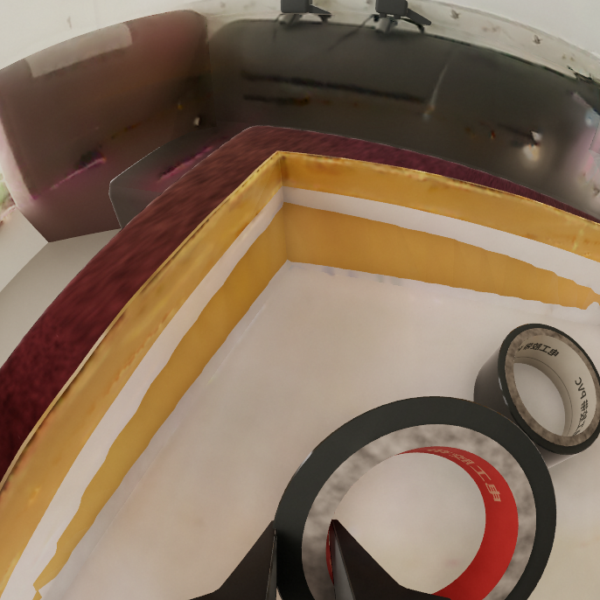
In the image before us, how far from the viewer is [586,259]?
126mm

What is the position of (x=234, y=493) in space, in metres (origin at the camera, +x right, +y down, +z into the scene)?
(-0.021, 0.063, 0.093)

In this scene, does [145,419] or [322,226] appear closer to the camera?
[145,419]

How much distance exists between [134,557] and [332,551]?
0.07m

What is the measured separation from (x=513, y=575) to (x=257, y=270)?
0.14m

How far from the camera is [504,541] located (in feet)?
0.16

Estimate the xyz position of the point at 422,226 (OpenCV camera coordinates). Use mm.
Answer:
(62, -37, 153)

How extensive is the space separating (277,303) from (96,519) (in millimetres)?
116

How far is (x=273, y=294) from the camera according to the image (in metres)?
0.15

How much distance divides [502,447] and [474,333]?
91 mm

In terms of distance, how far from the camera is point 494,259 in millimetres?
146

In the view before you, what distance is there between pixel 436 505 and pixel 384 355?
2.48 inches

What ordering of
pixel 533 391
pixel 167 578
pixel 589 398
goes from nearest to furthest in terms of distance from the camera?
pixel 167 578 → pixel 589 398 → pixel 533 391

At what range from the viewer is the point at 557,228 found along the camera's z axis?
0.13 metres

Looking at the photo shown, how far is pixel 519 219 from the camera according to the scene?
131mm

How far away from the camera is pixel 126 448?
0.09 meters

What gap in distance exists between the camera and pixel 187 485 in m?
0.09

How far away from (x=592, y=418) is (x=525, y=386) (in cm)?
3.7

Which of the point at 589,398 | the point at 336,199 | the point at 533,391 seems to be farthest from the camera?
the point at 336,199

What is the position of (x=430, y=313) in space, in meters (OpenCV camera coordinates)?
(0.061, 0.006, 0.143)

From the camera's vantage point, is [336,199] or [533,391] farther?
[336,199]

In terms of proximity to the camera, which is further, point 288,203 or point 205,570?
point 288,203

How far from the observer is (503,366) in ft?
0.33
